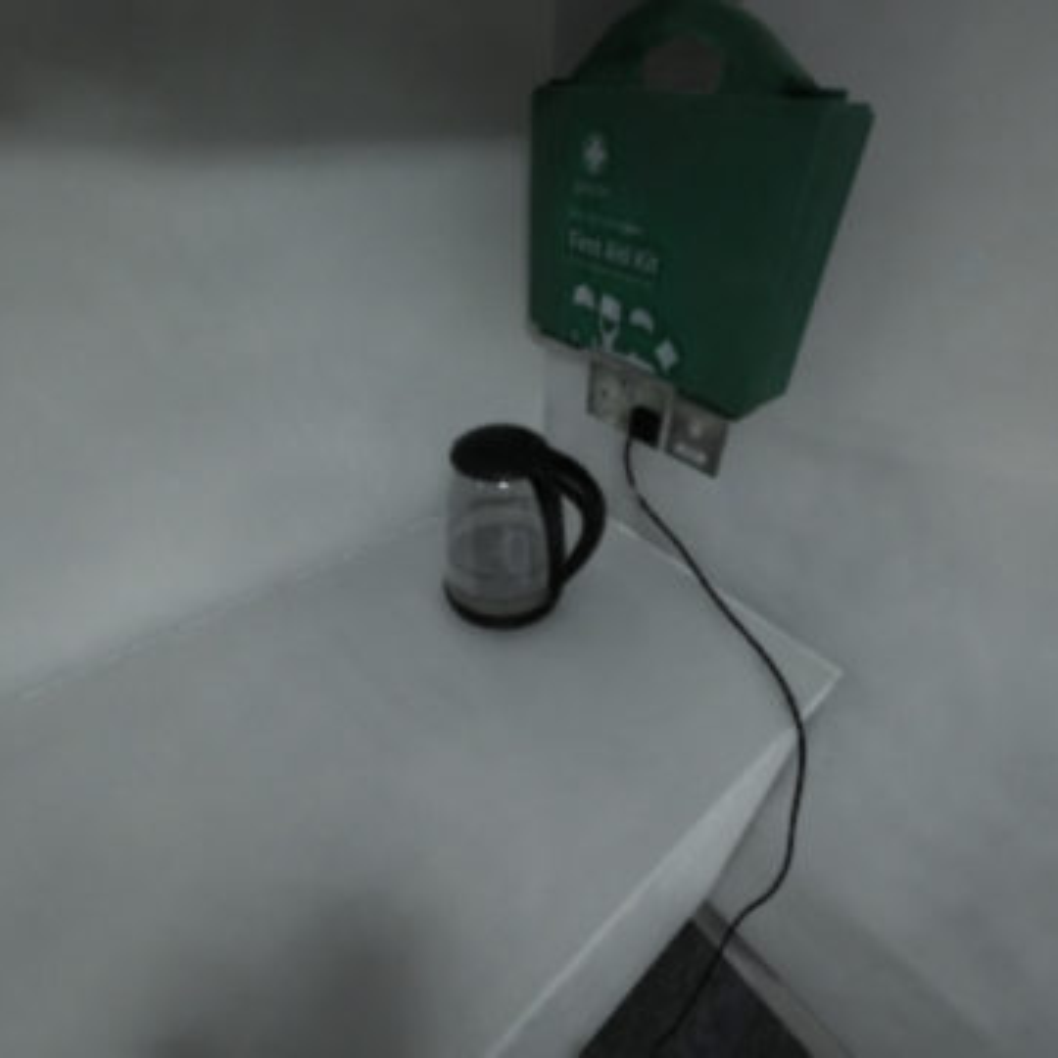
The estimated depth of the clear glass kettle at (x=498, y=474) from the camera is 60 cm.
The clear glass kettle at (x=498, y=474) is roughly 20 cm across.
